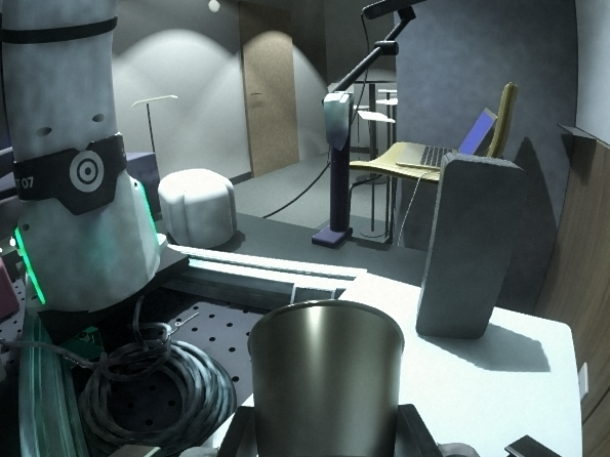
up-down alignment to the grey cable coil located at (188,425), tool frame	Down by 5.5 cm.
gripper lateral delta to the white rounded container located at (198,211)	Left by 17.0 cm.
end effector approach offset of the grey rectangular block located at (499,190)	5.0 cm.
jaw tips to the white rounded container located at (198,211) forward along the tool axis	31.7 cm.
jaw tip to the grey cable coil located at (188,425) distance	12.2 cm.
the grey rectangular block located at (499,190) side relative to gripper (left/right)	Right.
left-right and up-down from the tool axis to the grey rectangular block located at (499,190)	Right by 10.0 cm, up by 9.8 cm.
